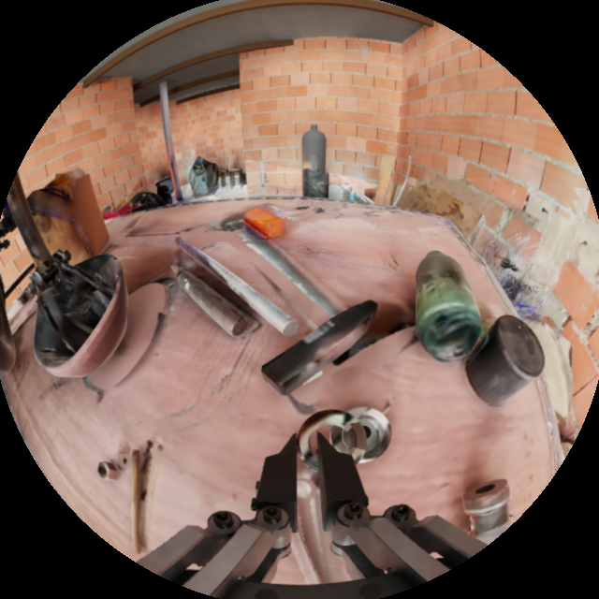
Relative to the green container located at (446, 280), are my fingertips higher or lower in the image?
lower
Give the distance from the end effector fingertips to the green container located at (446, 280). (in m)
0.159m
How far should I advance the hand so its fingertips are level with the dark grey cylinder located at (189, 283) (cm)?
9.6cm
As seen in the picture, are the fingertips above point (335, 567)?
yep
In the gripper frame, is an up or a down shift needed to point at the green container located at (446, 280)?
up
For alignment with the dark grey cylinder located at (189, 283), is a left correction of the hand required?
yep
